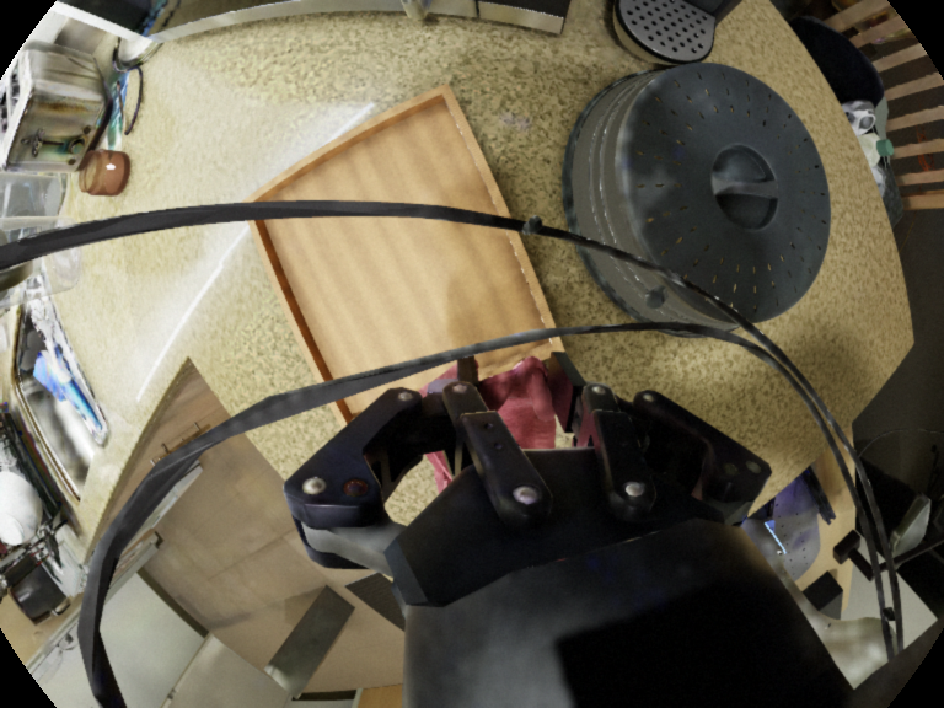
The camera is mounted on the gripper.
fingertips to the gray microwave cover at x=755, y=194 under 41 centimetres? (yes/no)
yes
